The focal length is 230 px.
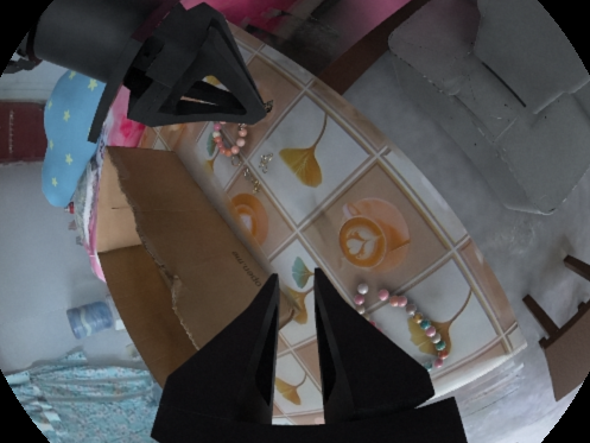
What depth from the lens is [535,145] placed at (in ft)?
0.758

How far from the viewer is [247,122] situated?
5.84 inches

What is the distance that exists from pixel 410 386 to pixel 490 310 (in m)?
0.175

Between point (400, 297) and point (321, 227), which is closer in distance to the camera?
point (400, 297)

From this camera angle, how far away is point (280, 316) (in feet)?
0.683

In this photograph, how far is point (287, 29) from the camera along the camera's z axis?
0.986ft

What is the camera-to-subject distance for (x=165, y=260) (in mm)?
170

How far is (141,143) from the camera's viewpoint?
1.183 ft

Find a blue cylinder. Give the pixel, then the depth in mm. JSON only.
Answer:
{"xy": [94, 314], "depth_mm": 1157}

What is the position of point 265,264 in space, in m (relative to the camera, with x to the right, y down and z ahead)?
(-0.033, 0.047, 0.248)

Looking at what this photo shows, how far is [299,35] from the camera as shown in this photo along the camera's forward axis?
316mm

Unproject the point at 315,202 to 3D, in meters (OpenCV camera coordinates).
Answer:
(0.019, -0.018, 0.210)

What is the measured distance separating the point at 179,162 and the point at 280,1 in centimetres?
32.4

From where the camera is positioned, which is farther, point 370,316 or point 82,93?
point 82,93

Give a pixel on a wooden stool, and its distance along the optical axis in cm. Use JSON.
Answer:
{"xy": [528, 304], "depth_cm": 36.4}

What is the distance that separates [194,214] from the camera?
0.798 ft

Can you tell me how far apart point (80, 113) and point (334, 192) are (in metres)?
0.814

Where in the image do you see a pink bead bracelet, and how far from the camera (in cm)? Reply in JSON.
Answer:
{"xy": [215, 134], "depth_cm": 25.7}

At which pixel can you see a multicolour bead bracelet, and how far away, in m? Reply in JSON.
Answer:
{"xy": [424, 322], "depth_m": 0.155}

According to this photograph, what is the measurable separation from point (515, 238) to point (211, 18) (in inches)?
30.35
